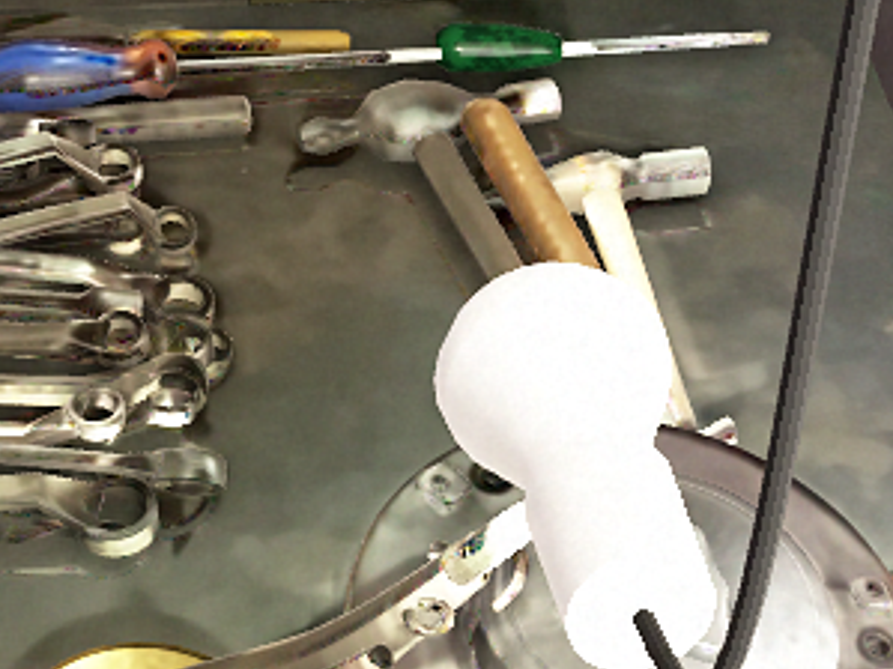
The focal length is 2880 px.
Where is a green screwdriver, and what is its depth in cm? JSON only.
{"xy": [479, 49], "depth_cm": 133.2}
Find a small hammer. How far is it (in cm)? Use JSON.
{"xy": [509, 162], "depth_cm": 124.2}
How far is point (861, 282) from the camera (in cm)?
126.1
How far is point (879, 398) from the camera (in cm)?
120.5
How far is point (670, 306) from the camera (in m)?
1.237
